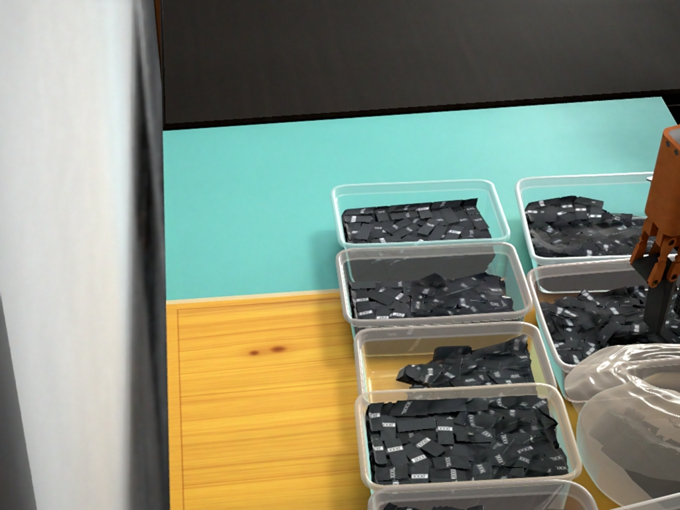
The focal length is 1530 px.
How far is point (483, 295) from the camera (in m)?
1.394
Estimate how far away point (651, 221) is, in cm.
124.2
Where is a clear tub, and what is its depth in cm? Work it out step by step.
Pixel: (467, 499)
Endpoints: (371, 494), (590, 494)
Size in the image = 590 - 371 = 219 px
Real size: about 15.9 cm
Distance from the camera = focal length * real size / size in the image = 1530 * 15.9 / 219 = 111.1 cm
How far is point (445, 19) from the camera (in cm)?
196.7
